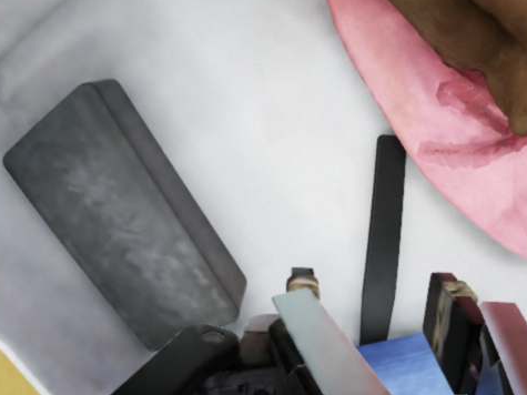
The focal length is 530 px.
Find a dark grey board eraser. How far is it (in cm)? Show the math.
Location: (135, 208)
Endpoints: (73, 259), (185, 184)
Size in pixels = √((185 − 73)² + (259 − 184)²) = 135 px
True size ≈ 5.6 cm
Depth = focal length × true size ÷ size in pixels = 530 × 5.6 ÷ 135 = 22.0 cm
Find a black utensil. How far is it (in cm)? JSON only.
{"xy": [386, 148], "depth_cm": 21.7}
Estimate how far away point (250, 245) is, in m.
0.241
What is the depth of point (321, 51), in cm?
21.1
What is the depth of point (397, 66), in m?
0.197
